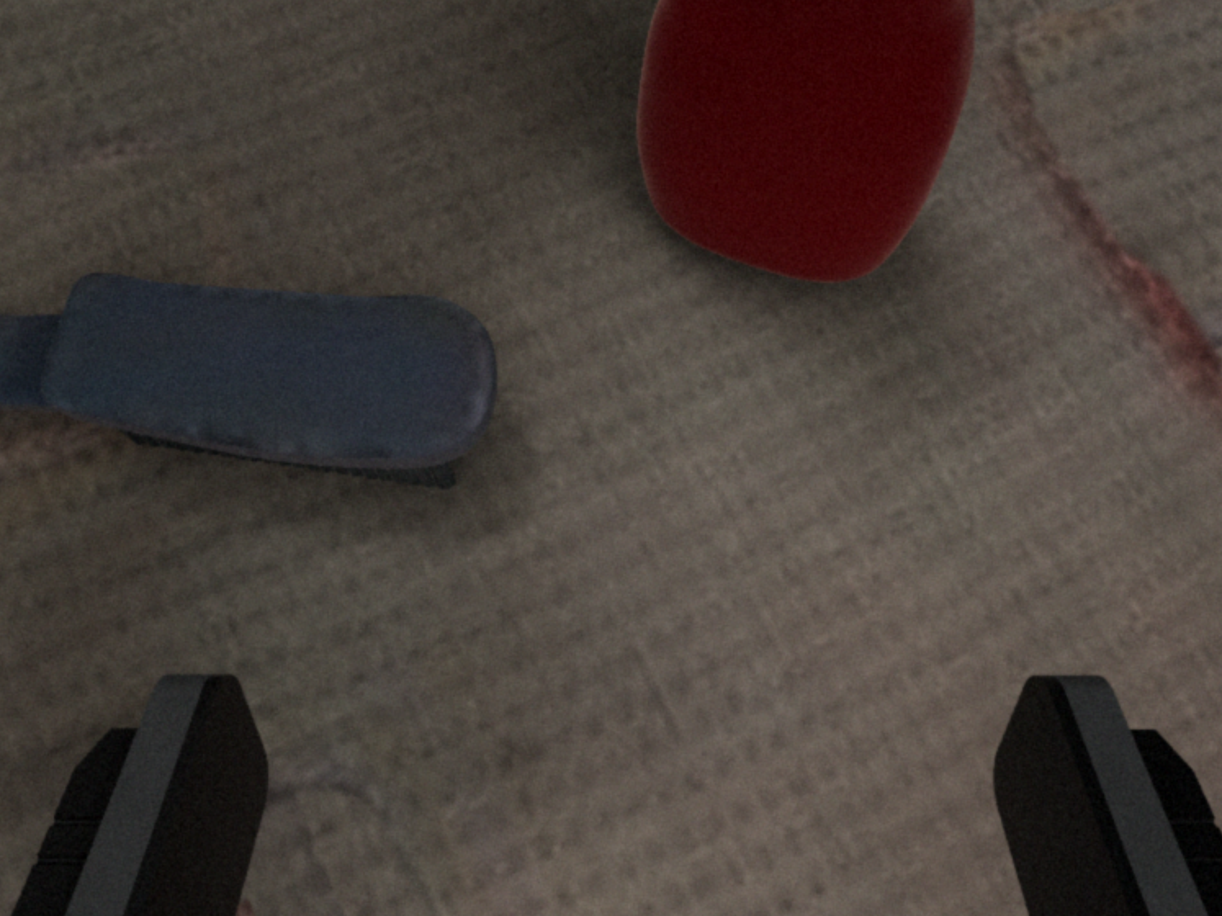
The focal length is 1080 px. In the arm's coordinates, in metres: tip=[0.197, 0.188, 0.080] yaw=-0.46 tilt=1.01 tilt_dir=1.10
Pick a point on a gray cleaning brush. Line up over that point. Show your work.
Gray cleaning brush: at (162, 367)
Spot straight below the gripper: (612, 742)
Error right in the picture ≈ -0.107 m
Error up in the picture ≈ 0.084 m
Picture right, in the arm's axes = (cos(yaw), sin(yaw)) = (cos(-0.46), sin(-0.46)) = (0.896, -0.444)
Picture up, in the arm's axes = (-sin(yaw), cos(yaw)) = (0.444, 0.896)
Move = error right * picture right + error up * picture up = -0.107 * (0.896, -0.444) + 0.084 * (0.444, 0.896) = (-0.059, 0.123) m
Target = tip + move = (0.197, 0.188) + (-0.059, 0.123) = (0.138, 0.311) m
Length of the move = sqrt((-0.059)^2 + 0.123^2) = 0.136 m
Lined up to begin with (within 0.02 m)? 0.136 >= 0.02, so no
